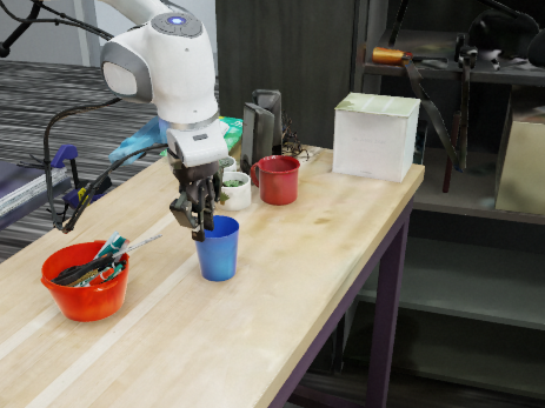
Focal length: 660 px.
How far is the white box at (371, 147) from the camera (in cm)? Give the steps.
True size ≈ 18.5 cm
Edge pixels: (368, 177), (378, 95)
Size in the image = √((378 - 368)² + (177 - 95)²) = 83 px
Distance from the camera = focal length × true size / size in the image = 660 × 18.5 / 83 = 147.1 cm
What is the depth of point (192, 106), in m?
0.917
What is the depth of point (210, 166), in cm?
99.2
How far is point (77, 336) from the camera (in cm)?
103.9
